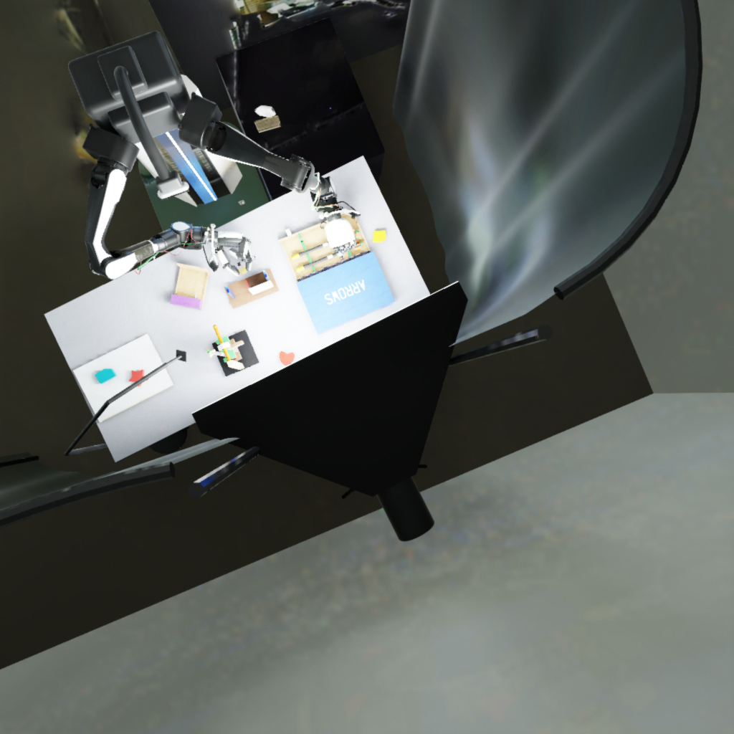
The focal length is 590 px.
- Compared with the point at column 266, row 398, is the point at column 236, row 294 farther from the camera? Yes or no?
= yes
- If you measured from the camera, would the point at column 238, row 255 or the point at column 209, row 416 be closer?
= point at column 209, row 416
- Tell me the distance from the viewpoint to the point at column 241, row 411. Give it in meters. No need to be exact.
= 1.4
- Say the depth of the point at column 247, row 226. Give it in meters. No need to be exact.
= 2.2
- Is the point at column 368, row 282 less than 1 meter out from the lens? Yes or no?
= no
- Give the 3D distance separating the point at column 368, row 282 and the point at column 209, row 416. Give it in meters. No need to be exact.
= 0.9
- So how far is the point at column 266, row 398 from the point at column 236, row 294? Give it in meters. No need to be exact.
= 0.9
